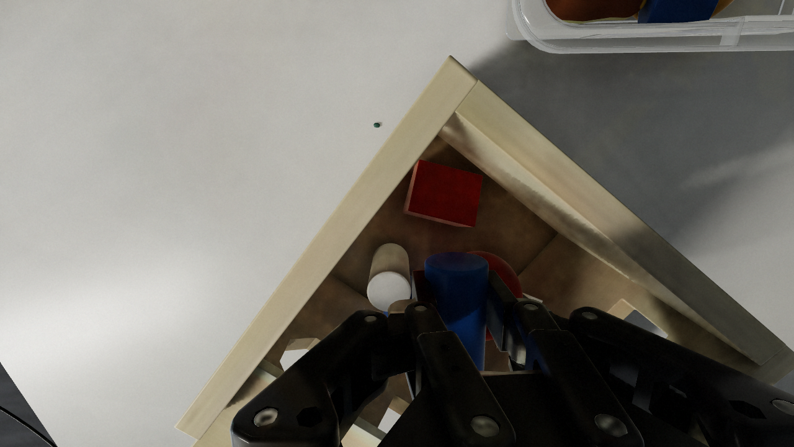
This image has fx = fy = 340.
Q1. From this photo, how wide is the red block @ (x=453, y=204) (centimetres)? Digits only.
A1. 4.2

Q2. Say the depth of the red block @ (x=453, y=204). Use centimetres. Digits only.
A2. 19.3

